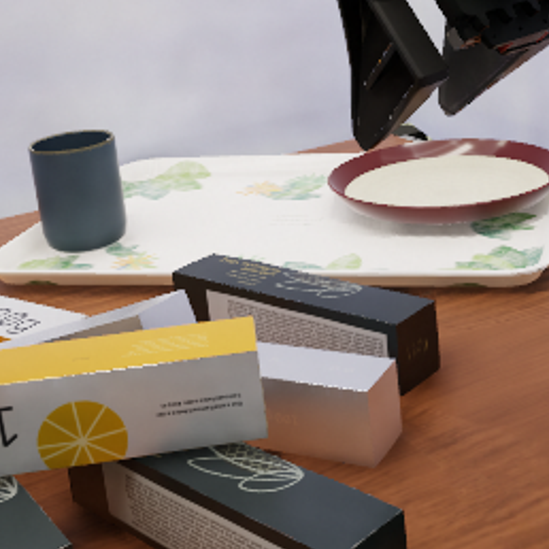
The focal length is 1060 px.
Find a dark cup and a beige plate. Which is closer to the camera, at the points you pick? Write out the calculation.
Dark cup: at (64, 171), depth: about 83.7 cm
Beige plate: at (418, 188), depth: about 93.2 cm
Depths: 83.7 < 93.2
Closer: dark cup
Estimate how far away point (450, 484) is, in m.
0.50
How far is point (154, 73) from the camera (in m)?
1.08
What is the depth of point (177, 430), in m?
0.46
